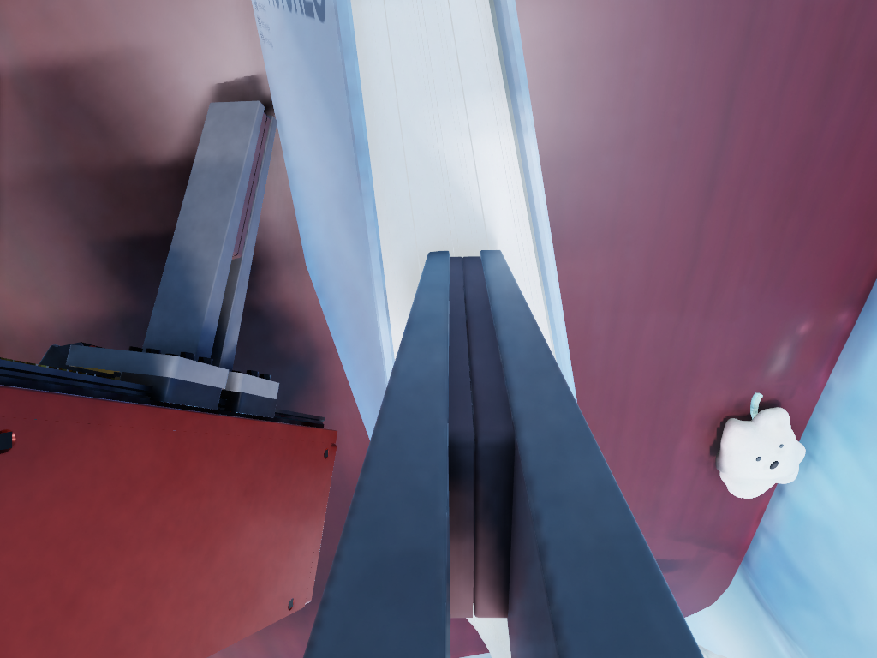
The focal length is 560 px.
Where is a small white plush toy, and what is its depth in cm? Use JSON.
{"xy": [742, 469], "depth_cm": 36.2}
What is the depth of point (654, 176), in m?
0.26
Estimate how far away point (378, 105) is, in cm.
7.8
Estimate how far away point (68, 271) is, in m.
0.24
